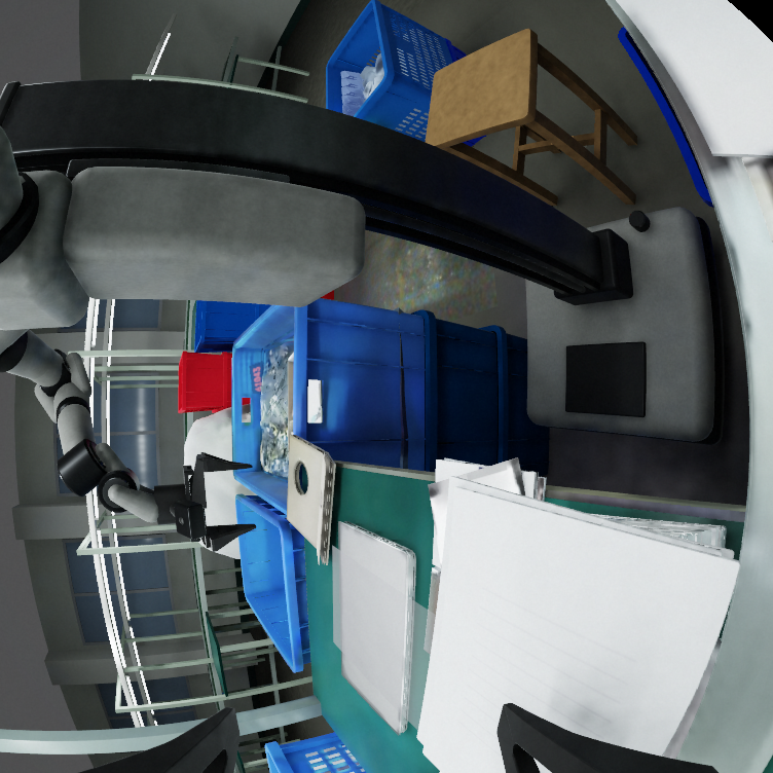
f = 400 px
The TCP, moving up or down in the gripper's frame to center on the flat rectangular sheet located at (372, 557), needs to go 70 millimeters down.
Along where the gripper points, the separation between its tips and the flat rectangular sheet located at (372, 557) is 353 millimeters.
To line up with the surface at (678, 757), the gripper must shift right.
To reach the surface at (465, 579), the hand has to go right.
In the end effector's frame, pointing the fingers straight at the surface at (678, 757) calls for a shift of 179 millimeters right and 87 millimeters down.
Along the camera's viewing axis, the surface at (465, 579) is 152 millimeters out.
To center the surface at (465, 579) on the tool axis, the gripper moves 40 millimeters right and 32 millimeters up.
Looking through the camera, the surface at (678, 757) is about 123 millimeters away.
